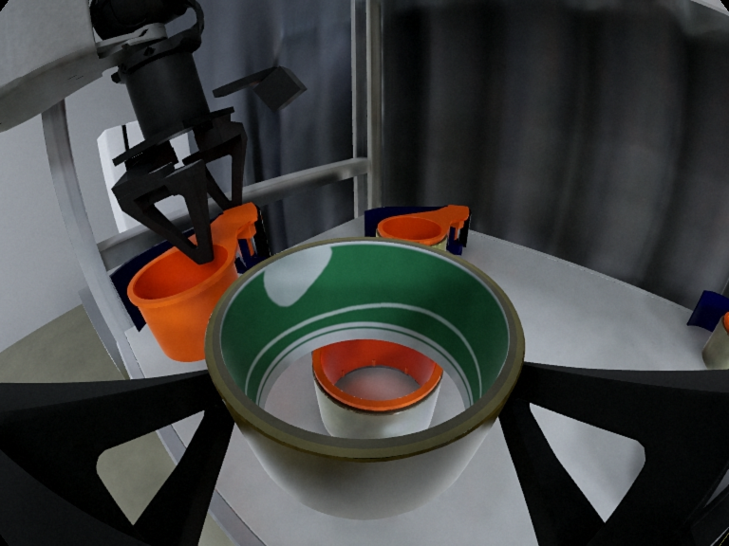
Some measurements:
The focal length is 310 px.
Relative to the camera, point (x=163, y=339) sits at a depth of 16.5 centimetres.
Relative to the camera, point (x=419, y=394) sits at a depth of 15.6 centimetres.
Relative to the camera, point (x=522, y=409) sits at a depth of 7.4 centimetres.
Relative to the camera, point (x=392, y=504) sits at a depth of 6.3 centimetres.
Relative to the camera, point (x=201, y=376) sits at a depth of 6.8 centimetres.
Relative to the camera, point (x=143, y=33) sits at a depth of 13.7 centimetres.
